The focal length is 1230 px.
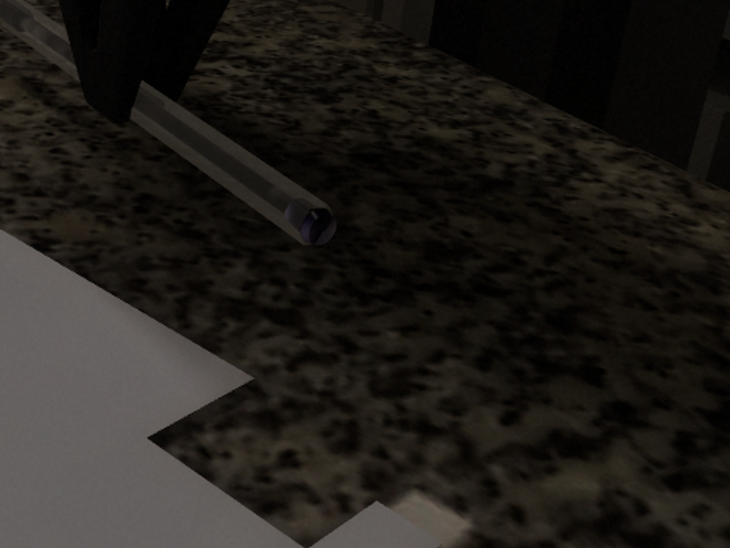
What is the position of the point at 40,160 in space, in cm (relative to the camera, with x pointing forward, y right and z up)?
(26.5, -7.1, 2.5)

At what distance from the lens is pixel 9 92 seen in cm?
30.0

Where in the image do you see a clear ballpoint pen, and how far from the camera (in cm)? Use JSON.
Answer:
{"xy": [168, 127], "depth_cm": 24.2}

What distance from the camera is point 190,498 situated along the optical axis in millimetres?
166

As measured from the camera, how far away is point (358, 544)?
0.163 metres

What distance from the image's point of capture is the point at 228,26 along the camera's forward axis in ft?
1.213

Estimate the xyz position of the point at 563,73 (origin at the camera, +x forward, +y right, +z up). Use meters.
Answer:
(0.611, 0.097, 0.098)

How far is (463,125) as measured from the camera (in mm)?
317

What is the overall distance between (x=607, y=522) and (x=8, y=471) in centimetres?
8.4

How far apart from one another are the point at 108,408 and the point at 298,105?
0.149 metres

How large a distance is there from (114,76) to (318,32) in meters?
0.140

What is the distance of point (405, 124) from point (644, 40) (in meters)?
0.307

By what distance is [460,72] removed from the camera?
356 millimetres

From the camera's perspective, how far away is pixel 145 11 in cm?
23.2

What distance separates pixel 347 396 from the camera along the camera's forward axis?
0.650 feet

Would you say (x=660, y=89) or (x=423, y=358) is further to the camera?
(x=660, y=89)

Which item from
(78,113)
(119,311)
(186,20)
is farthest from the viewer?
(78,113)

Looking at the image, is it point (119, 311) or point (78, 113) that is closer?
point (119, 311)
